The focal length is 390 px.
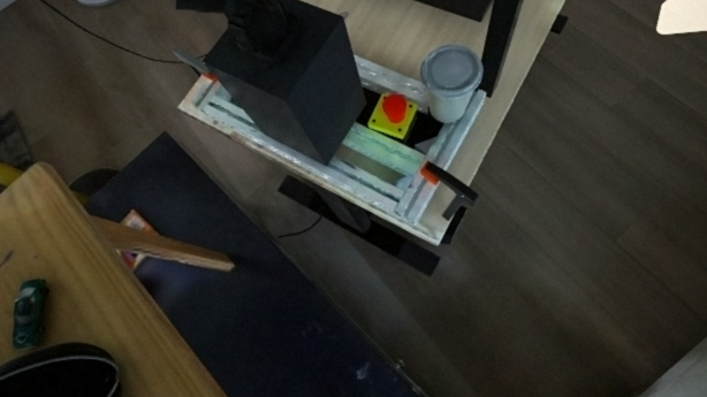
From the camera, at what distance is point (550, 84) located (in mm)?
1427

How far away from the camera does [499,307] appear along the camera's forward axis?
48.59 inches

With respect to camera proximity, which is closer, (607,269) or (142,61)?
(607,269)

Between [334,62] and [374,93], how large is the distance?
0.224 meters

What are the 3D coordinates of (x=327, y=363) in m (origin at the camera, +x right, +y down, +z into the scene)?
(-0.057, 0.370, 0.895)

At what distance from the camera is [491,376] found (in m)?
1.182

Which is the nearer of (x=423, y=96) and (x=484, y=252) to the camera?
(x=423, y=96)

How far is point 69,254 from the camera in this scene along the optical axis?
18.42 inches

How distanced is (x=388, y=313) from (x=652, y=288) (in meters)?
0.809

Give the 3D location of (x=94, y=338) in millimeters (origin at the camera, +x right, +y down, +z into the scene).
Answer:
(-275, 149, 431)

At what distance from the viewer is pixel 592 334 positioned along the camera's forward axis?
116.7 cm

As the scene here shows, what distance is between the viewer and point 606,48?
1430 mm

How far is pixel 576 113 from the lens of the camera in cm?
137.7

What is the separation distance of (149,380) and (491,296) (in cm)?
106.9

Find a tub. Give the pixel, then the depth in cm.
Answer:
(451,81), 56.5 cm

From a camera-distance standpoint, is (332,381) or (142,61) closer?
(332,381)

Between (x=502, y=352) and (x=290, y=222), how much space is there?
82.2 cm

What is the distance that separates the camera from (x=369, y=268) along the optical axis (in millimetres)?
1343
